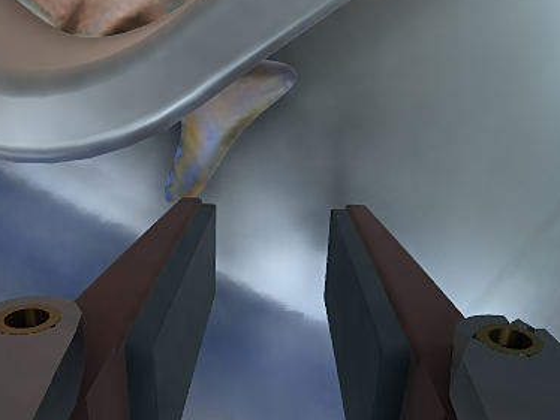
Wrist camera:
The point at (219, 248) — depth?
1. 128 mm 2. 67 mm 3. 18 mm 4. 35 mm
1
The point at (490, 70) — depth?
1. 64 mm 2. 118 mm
2
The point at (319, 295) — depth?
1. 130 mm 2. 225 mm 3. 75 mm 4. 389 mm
1
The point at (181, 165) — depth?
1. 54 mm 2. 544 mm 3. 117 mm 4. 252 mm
3
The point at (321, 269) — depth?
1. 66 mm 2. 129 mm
2
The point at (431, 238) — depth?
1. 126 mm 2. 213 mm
1
